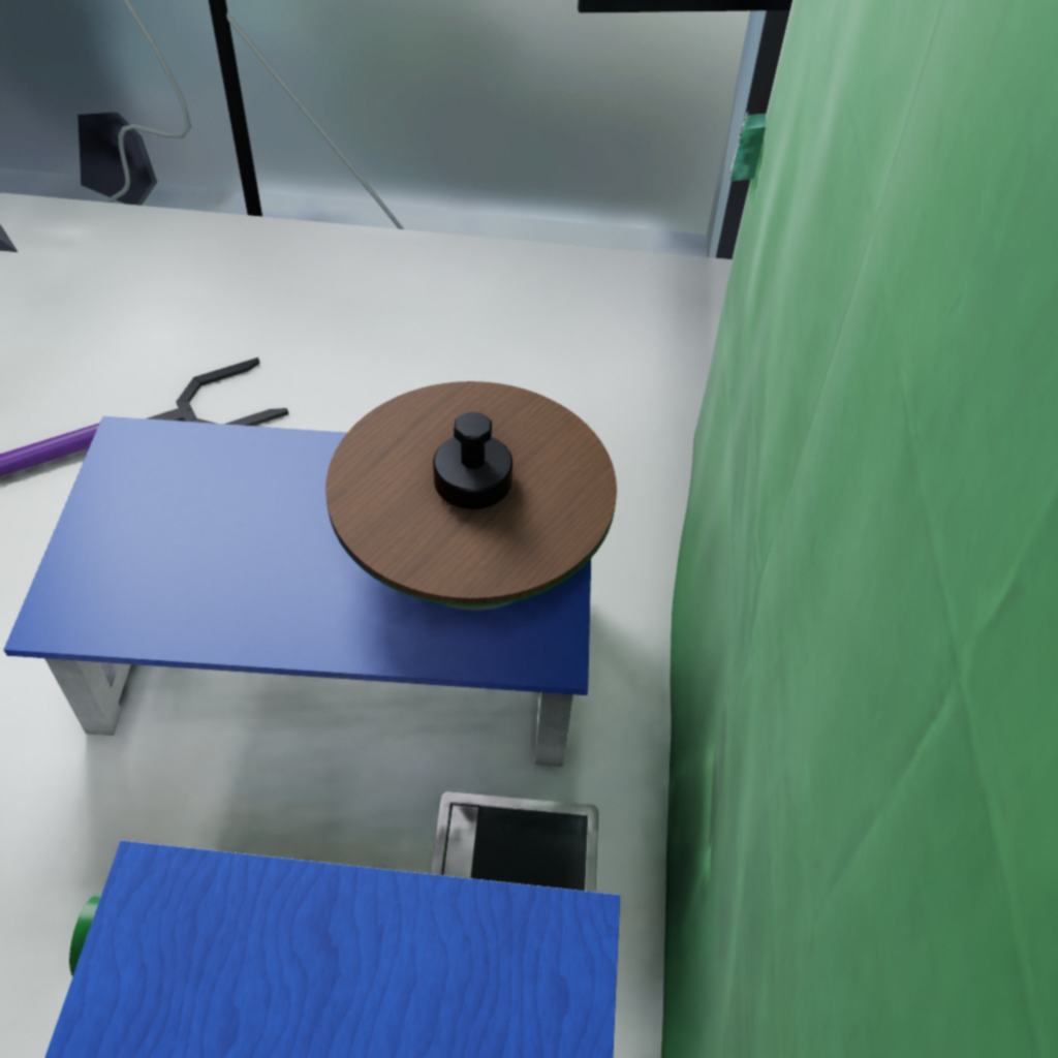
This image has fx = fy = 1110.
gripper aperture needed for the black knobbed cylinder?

4.2 centimetres

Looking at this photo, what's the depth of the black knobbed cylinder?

57.5 centimetres

